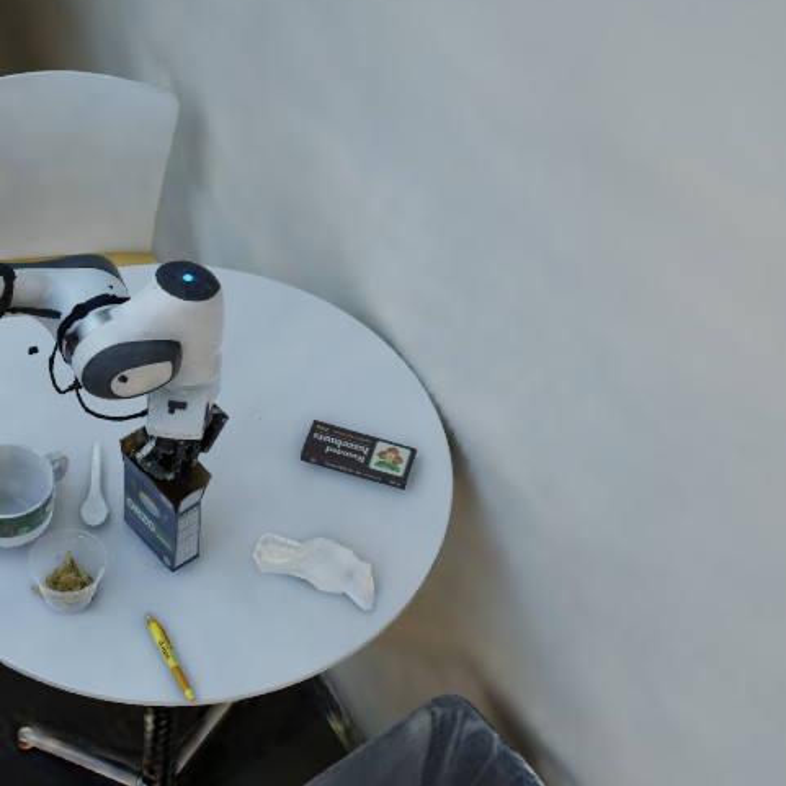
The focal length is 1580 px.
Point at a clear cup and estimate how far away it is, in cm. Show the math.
Location: (53, 554)
Edges: (45, 602), (83, 531)
Size in the image = √((83 − 45)² + (602 − 531)²) = 81 px
Actual size ≈ 9.9 cm
Depth = focal length × actual size ÷ size in the image = 1580 × 9.9 ÷ 81 = 193.1 cm
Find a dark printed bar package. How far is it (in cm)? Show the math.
Location: (368, 455)
Edges: (305, 439), (411, 469)
Size in the image = √((411 − 305)² + (469 − 439)²) = 110 px
Actual size ≈ 15.5 cm
Depth = focal length × actual size ÷ size in the image = 1580 × 15.5 ÷ 110 = 222.6 cm
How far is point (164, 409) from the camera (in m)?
1.786
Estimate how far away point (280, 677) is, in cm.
199.1
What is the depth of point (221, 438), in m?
2.223
